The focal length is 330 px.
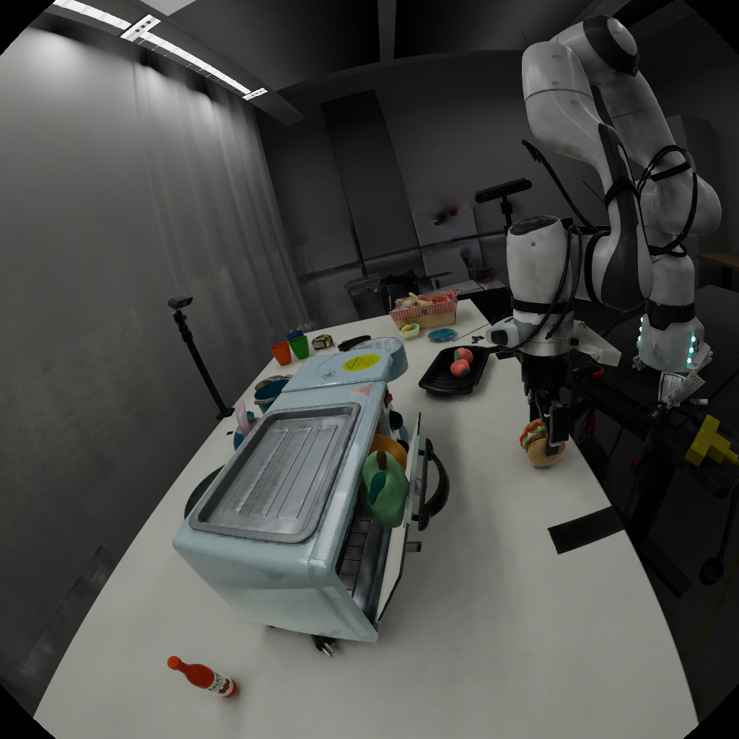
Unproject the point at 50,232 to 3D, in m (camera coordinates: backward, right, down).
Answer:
(-0.605, -0.947, -0.408)

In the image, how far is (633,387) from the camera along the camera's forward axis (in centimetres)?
56.1

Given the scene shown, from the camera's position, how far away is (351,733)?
0.201m

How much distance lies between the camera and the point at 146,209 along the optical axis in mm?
1045

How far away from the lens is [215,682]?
23.3 cm

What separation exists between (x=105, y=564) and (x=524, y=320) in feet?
3.796

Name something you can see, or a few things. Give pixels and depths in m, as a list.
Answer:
- light blue toy oven (334, 584): 0.230 m
- red toy bottle (224, 684): 0.243 m
- grey metal tray (286, 452): 0.391 m
- green toy pear (389, 506): 0.308 m

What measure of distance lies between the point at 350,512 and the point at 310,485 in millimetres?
60

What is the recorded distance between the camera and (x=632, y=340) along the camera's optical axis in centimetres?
75.1

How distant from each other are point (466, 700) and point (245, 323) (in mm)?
1855

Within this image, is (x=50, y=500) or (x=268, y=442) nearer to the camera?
(x=268, y=442)

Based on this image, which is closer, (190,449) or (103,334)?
(103,334)

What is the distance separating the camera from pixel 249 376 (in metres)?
1.751

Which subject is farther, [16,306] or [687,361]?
[16,306]

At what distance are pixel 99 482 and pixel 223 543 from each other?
80.3 centimetres

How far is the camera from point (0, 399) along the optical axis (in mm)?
444

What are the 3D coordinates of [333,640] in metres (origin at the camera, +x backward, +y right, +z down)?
(-0.317, -0.045, 0.336)

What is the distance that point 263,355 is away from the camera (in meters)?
1.960
